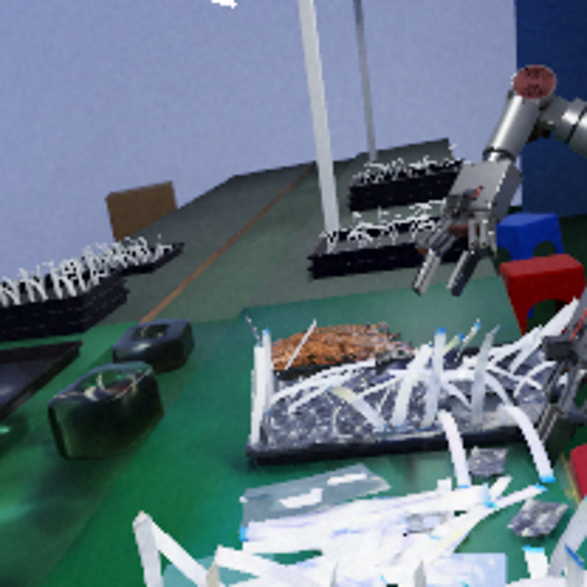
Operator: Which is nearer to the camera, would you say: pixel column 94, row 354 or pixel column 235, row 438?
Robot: Pixel column 235, row 438.
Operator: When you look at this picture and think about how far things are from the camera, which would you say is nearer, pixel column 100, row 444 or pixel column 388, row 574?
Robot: Pixel column 388, row 574.
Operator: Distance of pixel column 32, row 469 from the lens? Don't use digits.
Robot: One hundred twenty-two centimetres.
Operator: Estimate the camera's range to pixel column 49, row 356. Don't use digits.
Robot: One hundred seventy-eight centimetres.
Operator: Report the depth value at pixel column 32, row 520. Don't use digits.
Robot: One hundred four centimetres.
